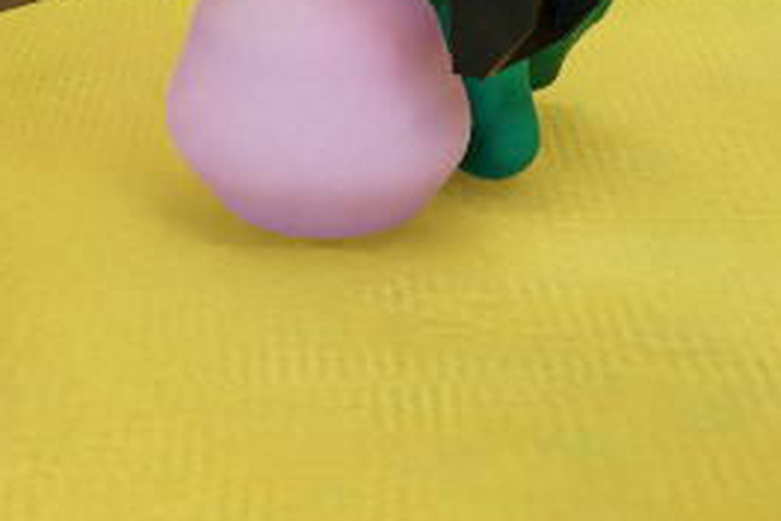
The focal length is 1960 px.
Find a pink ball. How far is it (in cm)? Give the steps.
Location: (323, 84)
Edges: (169, 91), (464, 91)
Apparent span = 464 - 169 = 295 px
Actual span ≈ 4.0 cm
Distance = focal length × actual span / apparent span = 1960 × 4.0 / 295 = 26.6 cm
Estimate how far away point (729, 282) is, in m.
0.268
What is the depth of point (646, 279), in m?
0.267
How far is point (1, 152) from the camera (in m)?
0.298
